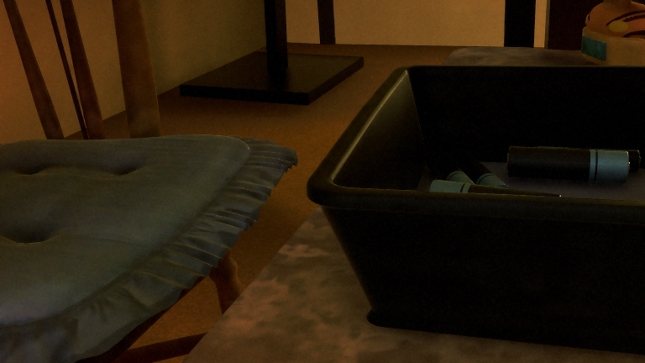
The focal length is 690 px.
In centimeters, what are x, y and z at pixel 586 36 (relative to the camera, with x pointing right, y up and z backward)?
(19.7, 10.8, -51.2)

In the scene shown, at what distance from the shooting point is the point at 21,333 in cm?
42.8

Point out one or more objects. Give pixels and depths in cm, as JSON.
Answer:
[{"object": "chair", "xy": [136, 79], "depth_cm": 80.2}, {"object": "battery", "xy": [531, 157], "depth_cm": 30.2}]

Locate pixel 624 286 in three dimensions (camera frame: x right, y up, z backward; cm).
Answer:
(8.1, -2.8, -18.6)

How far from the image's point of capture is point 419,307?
0.692ft

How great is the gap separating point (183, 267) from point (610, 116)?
321 millimetres

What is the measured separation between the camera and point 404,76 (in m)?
0.325

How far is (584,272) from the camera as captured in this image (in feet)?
0.609

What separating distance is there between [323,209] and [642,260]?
8.6 centimetres

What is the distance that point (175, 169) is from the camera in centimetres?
68.0

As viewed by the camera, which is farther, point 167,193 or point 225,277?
point 225,277

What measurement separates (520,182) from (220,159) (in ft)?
1.467

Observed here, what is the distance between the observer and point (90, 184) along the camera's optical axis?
661mm

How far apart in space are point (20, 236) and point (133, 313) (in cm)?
18.6

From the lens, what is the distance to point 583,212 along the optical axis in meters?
0.171

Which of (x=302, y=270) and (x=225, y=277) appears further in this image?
(x=225, y=277)

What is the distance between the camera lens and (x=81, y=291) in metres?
0.465

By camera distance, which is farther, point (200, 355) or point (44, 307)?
point (44, 307)
